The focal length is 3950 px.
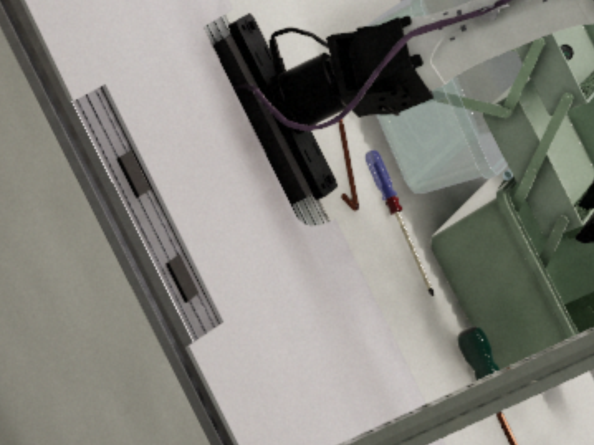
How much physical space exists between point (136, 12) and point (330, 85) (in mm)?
277

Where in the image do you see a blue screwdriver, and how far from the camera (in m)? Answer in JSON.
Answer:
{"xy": [392, 204], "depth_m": 4.294}

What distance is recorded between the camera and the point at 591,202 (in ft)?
14.133

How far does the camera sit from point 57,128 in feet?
11.581

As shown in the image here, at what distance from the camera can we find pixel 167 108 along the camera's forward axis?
3.742 m

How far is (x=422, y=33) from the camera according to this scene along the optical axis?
3926 mm

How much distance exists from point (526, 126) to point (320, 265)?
47.0cm

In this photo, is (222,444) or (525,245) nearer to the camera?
(222,444)

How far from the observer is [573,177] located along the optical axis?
4607 millimetres

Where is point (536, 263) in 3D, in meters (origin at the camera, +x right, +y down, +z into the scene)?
(0.264, 0.046, 4.345)

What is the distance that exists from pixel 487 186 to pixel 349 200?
49.6 cm

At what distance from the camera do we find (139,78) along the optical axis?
3.704m

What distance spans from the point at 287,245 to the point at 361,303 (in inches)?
6.81

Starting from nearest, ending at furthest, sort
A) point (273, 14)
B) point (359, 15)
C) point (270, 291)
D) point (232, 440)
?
point (232, 440), point (270, 291), point (273, 14), point (359, 15)

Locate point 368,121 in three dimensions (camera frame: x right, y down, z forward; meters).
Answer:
(0.079, -0.112, 4.391)

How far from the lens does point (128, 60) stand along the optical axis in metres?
3.696

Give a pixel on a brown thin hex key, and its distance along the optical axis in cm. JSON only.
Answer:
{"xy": [349, 202], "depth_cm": 417.2}

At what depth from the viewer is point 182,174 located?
3697 millimetres

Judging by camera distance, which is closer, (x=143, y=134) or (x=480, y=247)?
(x=143, y=134)

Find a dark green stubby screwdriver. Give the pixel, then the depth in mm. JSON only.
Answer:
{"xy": [475, 351], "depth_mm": 4299}
